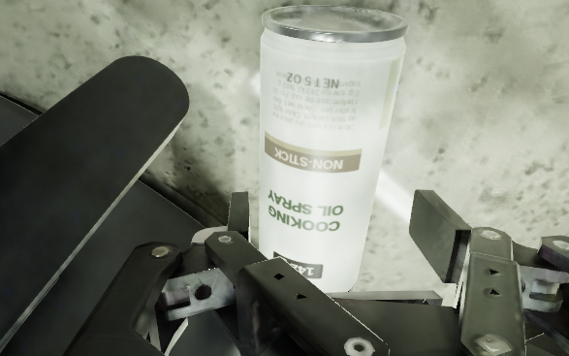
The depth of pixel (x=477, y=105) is 7.0 in.
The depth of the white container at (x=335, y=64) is 5.0 in.
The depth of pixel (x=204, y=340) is 6.9 in.
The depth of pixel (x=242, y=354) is 4.2 in.
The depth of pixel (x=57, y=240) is 3.9 in.
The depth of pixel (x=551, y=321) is 4.7 in.
